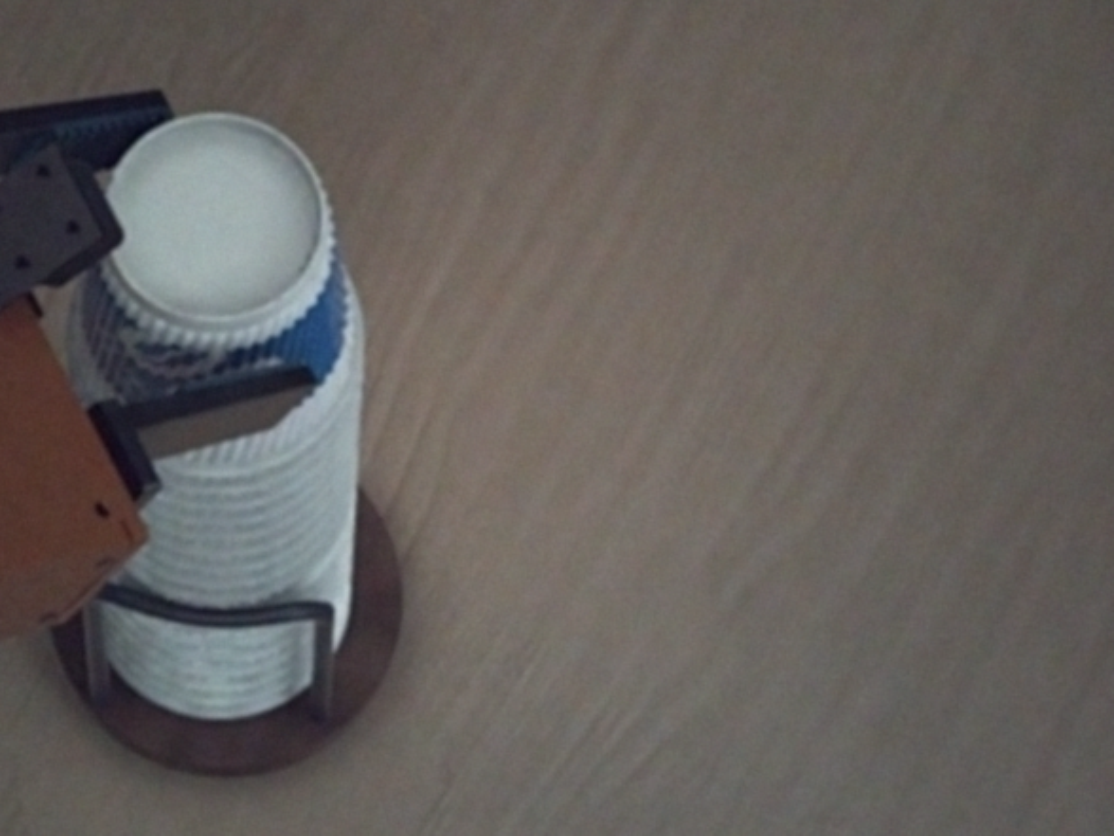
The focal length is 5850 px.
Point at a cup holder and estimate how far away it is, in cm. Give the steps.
Pixel: (345, 685)
Edge pixels: (91, 717), (403, 594)
Apparent size = sqrt((403 - 91)^2 + (717 - 594)^2) = 335 px
True size ≈ 10.2 cm
Depth = focal length * true size / apparent size = 5850 * 10.2 / 335 = 178.1 cm
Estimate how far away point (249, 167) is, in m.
1.485
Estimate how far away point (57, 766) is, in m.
1.772
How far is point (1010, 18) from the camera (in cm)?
186.3
